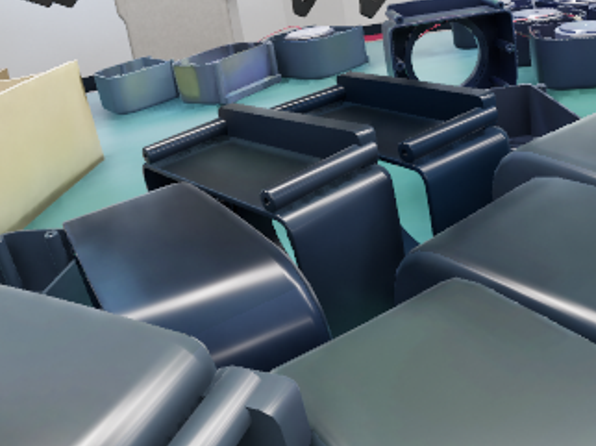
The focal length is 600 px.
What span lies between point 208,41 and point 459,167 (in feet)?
2.606

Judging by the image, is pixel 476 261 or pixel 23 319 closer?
pixel 23 319

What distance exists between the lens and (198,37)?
0.873 metres

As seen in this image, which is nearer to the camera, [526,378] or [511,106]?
[526,378]

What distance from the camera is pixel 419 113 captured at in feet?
0.582

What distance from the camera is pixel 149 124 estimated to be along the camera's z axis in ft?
1.542

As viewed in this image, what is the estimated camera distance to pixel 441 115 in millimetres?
169

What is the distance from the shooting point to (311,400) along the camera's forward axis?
0.241 ft

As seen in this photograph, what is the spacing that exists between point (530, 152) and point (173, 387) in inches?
3.90

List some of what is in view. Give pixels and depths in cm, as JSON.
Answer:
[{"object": "dark housing", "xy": [89, 419], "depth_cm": 5.6}]

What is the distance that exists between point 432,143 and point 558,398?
9.2 centimetres

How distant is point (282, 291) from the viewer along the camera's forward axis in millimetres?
106

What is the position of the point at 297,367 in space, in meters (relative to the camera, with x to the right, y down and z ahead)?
(0.000, 0.020, 0.081)

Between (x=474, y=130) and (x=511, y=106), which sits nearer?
(x=474, y=130)

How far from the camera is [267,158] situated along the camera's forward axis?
0.169 meters

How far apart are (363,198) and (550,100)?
14.4 cm

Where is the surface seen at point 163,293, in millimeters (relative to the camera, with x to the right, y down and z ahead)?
(-24, 13, 104)

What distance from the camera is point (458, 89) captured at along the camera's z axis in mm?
162
